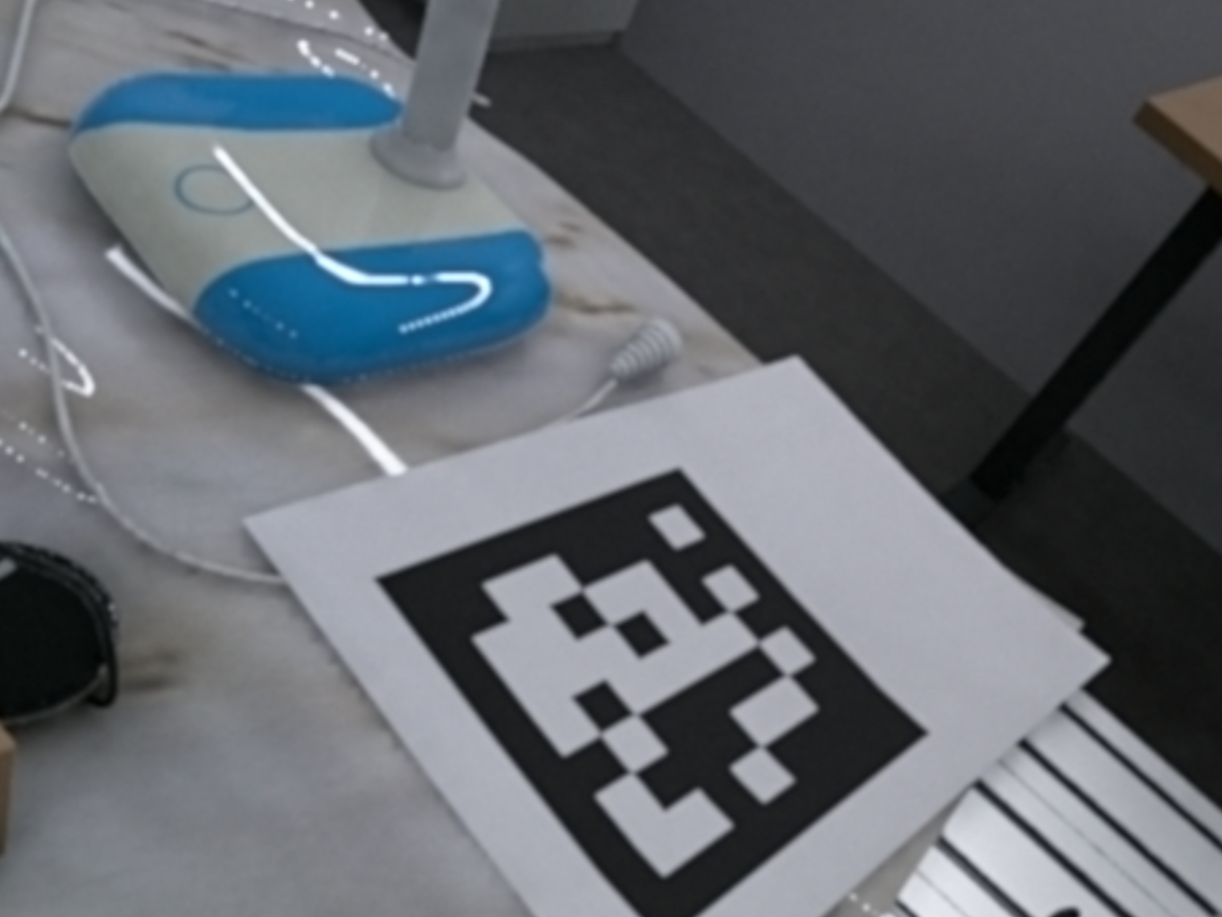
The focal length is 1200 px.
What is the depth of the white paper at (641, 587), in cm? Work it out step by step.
True span ≈ 21.8 cm
Opposite edges: (511, 441), (883, 859)
Apparent span = √((883 − 511)² + (859 − 441)²) = 560 px
Depth = focal length × true span / apparent span = 1200 × 21.8 / 560 = 46.7 cm
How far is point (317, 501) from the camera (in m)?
0.418
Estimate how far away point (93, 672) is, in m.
0.337
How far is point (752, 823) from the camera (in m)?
0.418
